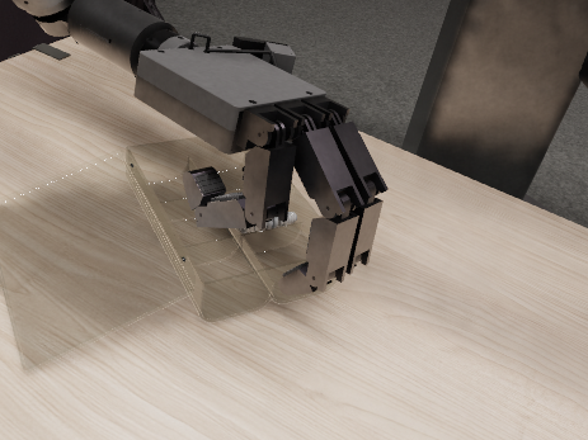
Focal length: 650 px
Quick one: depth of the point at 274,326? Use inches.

19.6 in

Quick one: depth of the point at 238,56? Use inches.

19.4 in

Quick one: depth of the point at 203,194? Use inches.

17.8 in

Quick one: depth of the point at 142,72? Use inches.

17.6 in

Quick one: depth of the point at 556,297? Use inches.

23.1 in

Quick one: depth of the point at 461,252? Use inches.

24.0 in

